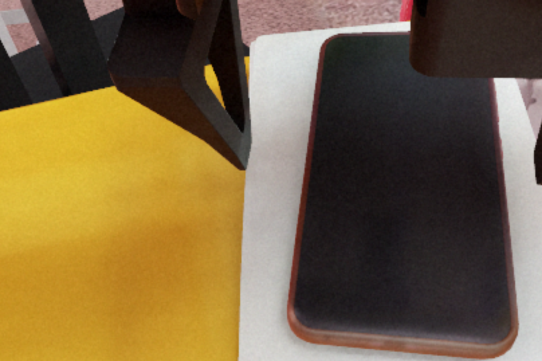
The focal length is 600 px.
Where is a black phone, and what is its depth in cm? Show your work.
Pixel: (388, 181)
Edges: (303, 182), (506, 201)
Span in the image = √((506 − 303)² + (201 − 182)²) = 204 px
Physical span ≈ 7.8 cm
Distance from the camera = focal length × physical span ÷ span in the image = 600 × 7.8 ÷ 204 = 22.9 cm
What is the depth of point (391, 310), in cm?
20.5
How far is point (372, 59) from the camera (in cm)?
28.1
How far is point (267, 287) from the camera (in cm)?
22.9
